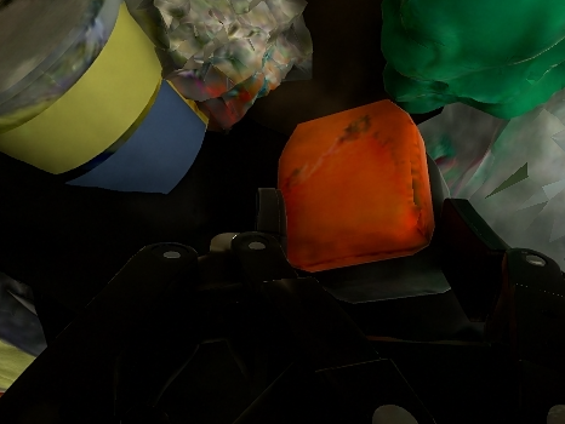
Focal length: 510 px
pixel (85, 12) or pixel (353, 402) farther away	pixel (85, 12)
depth at the crumpled wrapper at (204, 40) (mm)	162
range the crumpled wrapper at (204, 40) to pixel (235, 388) (mm)	125
camera-to-pixel (548, 338) distance (mm)	88
farther of pixel (502, 400) and pixel (433, 10)	pixel (433, 10)
pixel (416, 359) z-depth (mm)	93
